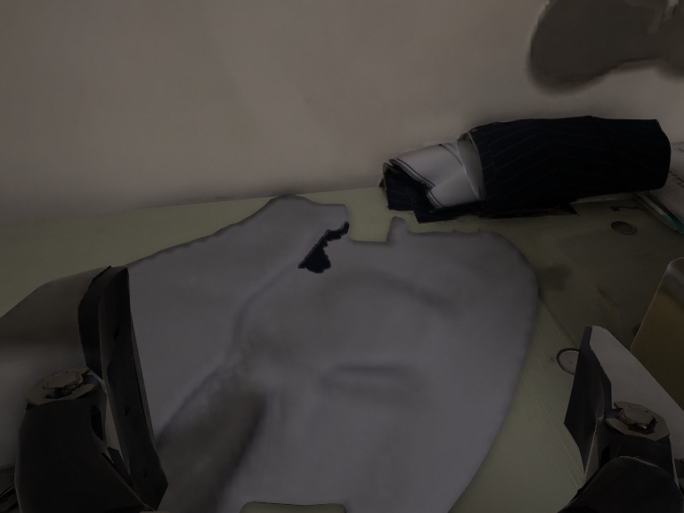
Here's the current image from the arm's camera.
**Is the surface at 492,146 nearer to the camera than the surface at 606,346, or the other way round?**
The closer one is the surface at 606,346.

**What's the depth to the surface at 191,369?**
14.2 inches, roughly.

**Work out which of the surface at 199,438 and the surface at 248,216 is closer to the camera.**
The surface at 199,438 is closest.

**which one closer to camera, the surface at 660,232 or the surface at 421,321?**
The surface at 421,321 is closer to the camera.

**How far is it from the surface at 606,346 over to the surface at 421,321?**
Roughly 11.3 inches in a straight line.

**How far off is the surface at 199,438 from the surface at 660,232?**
It's about 18.4 inches.

